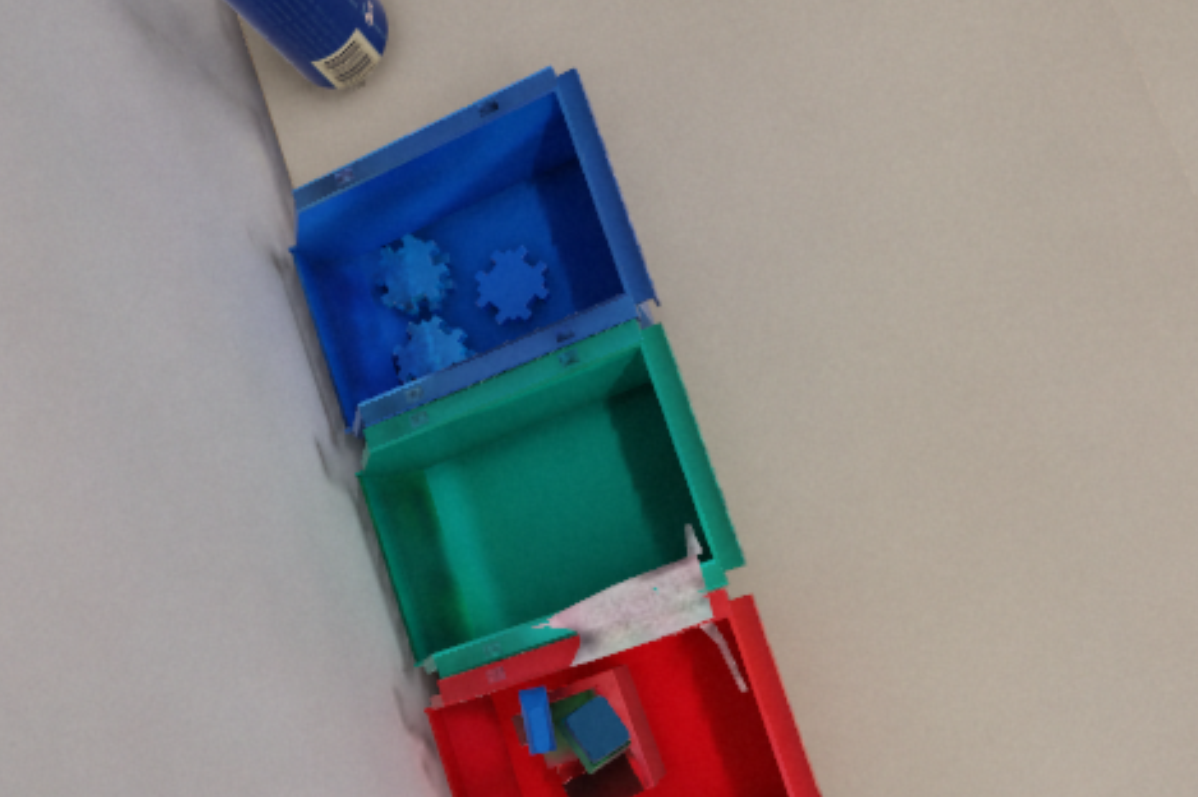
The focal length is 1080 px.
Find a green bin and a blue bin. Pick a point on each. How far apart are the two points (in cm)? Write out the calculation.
Green bin: pixel (604, 504), depth ≈ 55.0 cm
Blue bin: pixel (468, 203), depth ≈ 57.0 cm
Offset across the image ≈ 17.4 cm
Depth offset = 57.0 - 55.0 = 2.0 cm
Distance = sqrt(offset across the image^2 + depth offset^2) = sqrt(17.4^2 + 2.0^2) = 17.5 cm
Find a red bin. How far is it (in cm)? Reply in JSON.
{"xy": [754, 775], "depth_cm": 52.6}
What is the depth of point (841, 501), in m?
0.520
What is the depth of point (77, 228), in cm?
39.9
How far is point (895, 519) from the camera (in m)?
0.513
